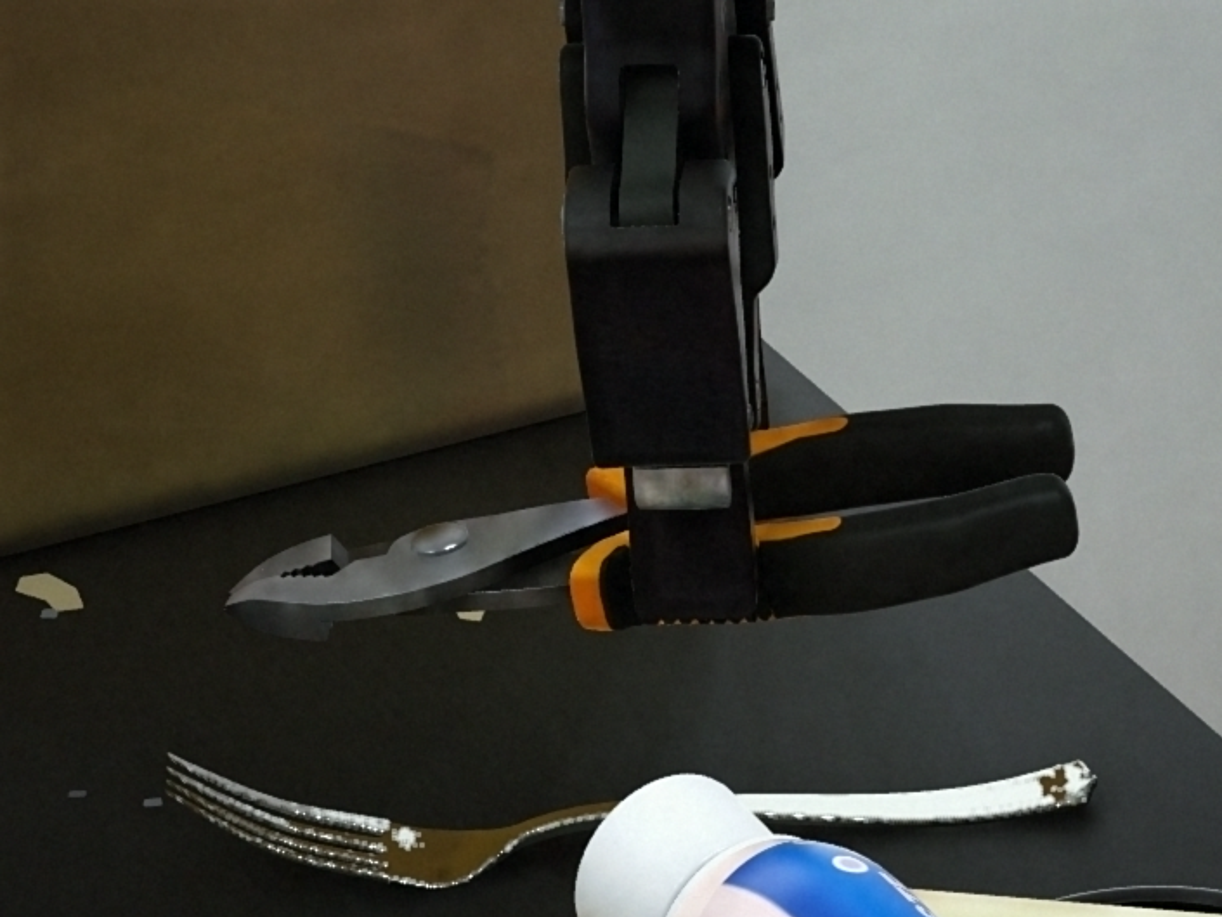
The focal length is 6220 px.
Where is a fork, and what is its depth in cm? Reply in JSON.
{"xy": [435, 871], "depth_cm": 127.0}
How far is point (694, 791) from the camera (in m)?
0.920
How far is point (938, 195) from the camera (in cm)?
202.0
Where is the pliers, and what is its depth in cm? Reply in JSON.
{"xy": [862, 557], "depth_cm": 110.2}
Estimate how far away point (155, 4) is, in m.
1.385
